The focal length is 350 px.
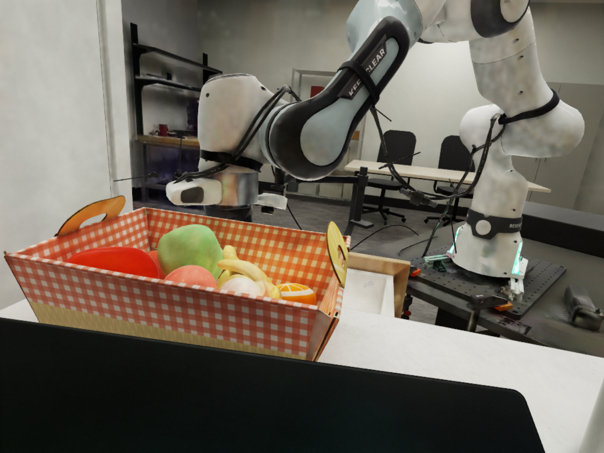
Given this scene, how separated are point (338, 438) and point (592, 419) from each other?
21.8 cm

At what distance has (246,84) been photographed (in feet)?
1.526

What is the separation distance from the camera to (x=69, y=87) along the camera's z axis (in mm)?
493

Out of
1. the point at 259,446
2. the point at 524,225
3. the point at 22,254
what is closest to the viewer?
the point at 259,446

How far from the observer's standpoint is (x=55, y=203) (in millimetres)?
499

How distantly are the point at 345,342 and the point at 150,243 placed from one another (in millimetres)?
267

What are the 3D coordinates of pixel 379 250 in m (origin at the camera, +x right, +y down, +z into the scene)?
(0.235, 0.072, 1.064)

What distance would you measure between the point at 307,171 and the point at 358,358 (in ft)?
0.751

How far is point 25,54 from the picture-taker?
428 mm

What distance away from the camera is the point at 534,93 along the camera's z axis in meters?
0.691

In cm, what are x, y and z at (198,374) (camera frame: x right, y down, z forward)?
(-4.7, 6.8, 16.1)

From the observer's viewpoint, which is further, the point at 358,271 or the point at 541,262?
the point at 541,262

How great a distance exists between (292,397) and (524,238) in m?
1.450

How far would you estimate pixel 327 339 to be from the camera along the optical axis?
25.5 centimetres

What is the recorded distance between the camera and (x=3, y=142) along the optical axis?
1.373ft

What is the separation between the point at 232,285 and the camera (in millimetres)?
303

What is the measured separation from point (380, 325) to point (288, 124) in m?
0.263

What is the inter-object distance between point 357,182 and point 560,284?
676 millimetres

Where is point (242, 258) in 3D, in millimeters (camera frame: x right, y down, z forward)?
(-71, 38, 420)

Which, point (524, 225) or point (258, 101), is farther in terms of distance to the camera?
point (524, 225)

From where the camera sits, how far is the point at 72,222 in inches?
12.79

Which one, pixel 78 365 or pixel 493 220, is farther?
pixel 493 220

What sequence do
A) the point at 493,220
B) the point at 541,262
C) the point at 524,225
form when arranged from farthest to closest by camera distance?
the point at 524,225, the point at 541,262, the point at 493,220
